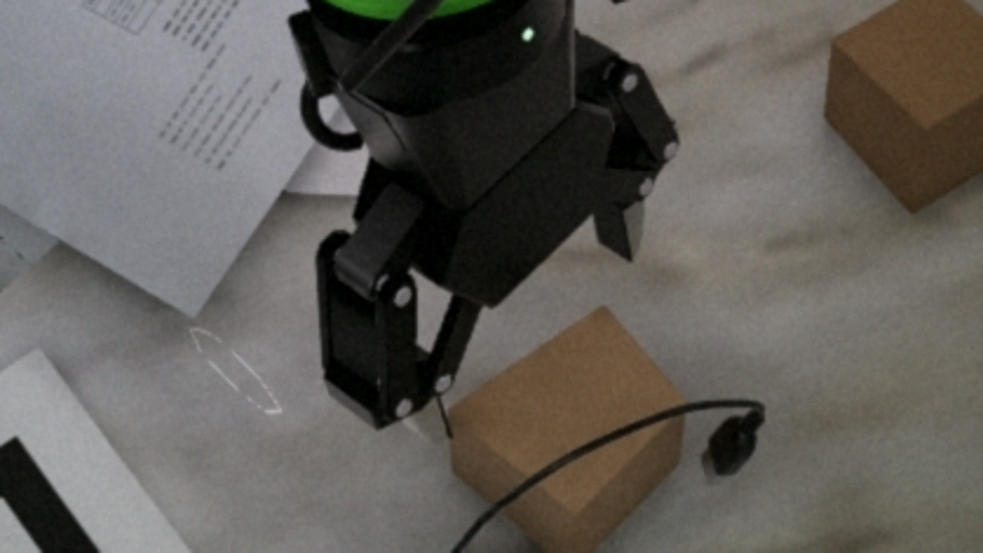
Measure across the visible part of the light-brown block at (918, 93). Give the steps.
Physical size: about 7.6 cm
Edges: (871, 16), (971, 178)
Apparent size = sqrt((971 - 871)^2 + (178 - 16)^2) = 190 px
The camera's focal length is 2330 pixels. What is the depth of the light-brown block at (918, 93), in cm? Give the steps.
Distance from the camera = focal length * physical size / apparent size = 2330 * 7.6 / 190 = 93.2 cm
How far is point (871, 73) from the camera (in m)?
0.88
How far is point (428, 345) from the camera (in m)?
0.89
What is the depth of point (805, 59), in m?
0.95
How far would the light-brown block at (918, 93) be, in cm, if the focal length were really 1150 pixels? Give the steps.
Distance from the camera = focal length * physical size / apparent size = 1150 * 7.6 / 190 = 46.0 cm
